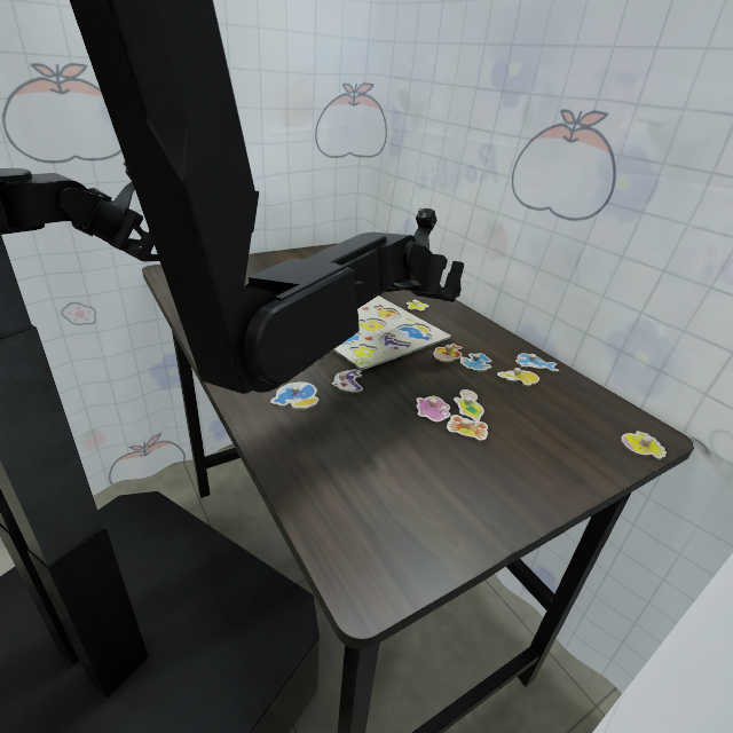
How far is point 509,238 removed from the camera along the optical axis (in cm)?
95.0

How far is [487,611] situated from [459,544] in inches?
34.27

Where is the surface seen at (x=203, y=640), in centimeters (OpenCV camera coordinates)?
(-30.3, 51.0, 88.8)

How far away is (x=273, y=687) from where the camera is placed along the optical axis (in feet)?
2.723

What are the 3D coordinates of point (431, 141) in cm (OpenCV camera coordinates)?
(14.7, -51.1, 108.5)

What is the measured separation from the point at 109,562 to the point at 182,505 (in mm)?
799

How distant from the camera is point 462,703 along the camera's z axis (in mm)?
933

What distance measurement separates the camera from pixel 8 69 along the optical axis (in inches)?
33.22

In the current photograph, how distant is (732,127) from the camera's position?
2.042ft

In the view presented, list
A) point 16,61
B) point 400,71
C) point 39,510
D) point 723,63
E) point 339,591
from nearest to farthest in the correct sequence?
point 339,591
point 39,510
point 723,63
point 16,61
point 400,71

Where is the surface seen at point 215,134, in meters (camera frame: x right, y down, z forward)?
(-0.118, -0.181, 0.373)

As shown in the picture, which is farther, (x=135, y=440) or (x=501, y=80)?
(x=135, y=440)

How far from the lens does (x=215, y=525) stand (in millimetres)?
1413

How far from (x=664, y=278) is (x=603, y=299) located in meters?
0.101

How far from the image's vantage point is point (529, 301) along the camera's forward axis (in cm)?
93.2

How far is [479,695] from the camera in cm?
94.7

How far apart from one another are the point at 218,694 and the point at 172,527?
38.9cm

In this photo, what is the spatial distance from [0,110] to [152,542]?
89.7cm

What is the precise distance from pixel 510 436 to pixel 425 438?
0.126 metres

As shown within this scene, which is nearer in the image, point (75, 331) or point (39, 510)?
point (39, 510)

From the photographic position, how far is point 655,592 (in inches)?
33.73

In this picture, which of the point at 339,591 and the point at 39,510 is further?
the point at 39,510

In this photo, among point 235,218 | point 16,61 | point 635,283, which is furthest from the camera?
point 16,61
